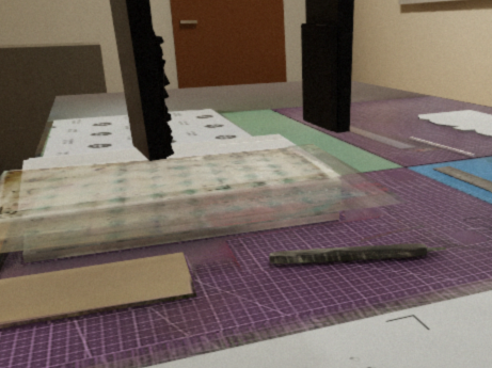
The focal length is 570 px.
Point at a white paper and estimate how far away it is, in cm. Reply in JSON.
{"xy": [280, 140], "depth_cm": 71.9}
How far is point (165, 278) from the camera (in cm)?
42.3
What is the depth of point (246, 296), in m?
0.402
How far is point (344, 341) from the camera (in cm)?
33.8
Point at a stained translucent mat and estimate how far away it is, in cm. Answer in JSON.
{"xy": [137, 196], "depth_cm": 49.2}
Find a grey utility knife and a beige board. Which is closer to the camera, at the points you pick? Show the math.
Grey utility knife: at (342, 252), depth ≈ 45.1 cm
Beige board: at (24, 306), depth ≈ 38.6 cm
Compare the depths: 38.6 < 45.1
Closer: beige board
